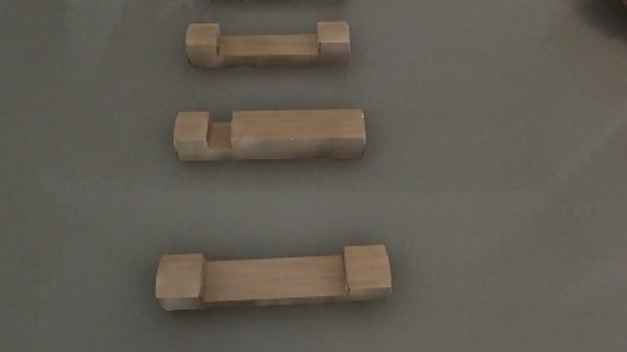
How long is the light wooden bar at [302, 140] in actual size (inches)? No need to be exact. Number only.
Answer:
2
Check whether the width of the light wooden bar at [302, 140] is under 1 inch. (Y/N)
Answer:
Y
How far is the light wooden bar at [302, 140] from me, looking through this camera (inches)? No need to be exact. Number only.
Answer:
5
